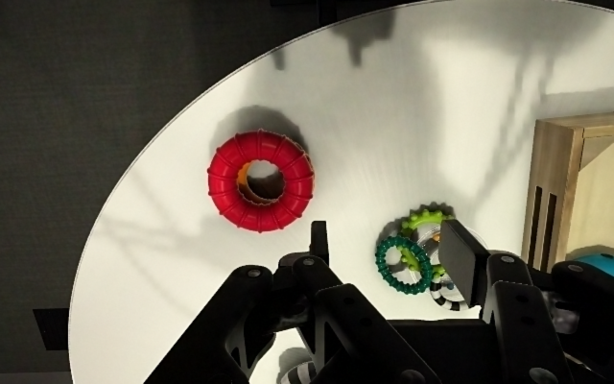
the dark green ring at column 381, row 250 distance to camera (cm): 37.0
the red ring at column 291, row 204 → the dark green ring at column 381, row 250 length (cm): 11.8
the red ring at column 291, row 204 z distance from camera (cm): 31.4
